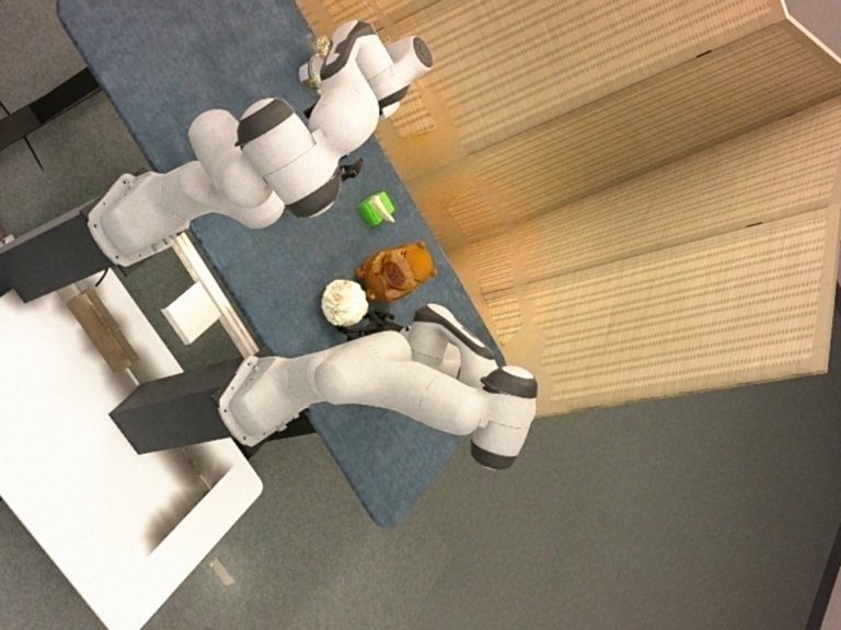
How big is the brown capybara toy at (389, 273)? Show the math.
Real span: about 19.2 cm
Edge pixels: (365, 285), (430, 256)
Span in the image = sqrt((430 - 365)^2 + (285 - 256)^2) = 71 px
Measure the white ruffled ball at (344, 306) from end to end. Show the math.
Real span: about 11.4 cm
Edge pixels: (344, 280), (344, 325)
Span in the image = 325 - 280 = 45 px
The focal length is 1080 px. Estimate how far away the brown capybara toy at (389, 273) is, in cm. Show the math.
Distance from the camera = focal length * real span / span in the image = 1080 * 19.2 / 71 = 292.1 cm
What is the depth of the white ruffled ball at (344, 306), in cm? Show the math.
Distance from the camera = focal length * real span / span in the image = 1080 * 11.4 / 45 = 273.6 cm
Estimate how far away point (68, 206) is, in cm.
310.3
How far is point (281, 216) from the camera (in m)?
2.691
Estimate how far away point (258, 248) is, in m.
2.617
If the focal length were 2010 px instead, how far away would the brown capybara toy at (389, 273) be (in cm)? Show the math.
Distance from the camera = focal length * real span / span in the image = 2010 * 19.2 / 71 = 543.5 cm
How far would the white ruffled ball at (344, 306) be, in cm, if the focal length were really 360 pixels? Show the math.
Distance from the camera = focal length * real span / span in the image = 360 * 11.4 / 45 = 91.2 cm
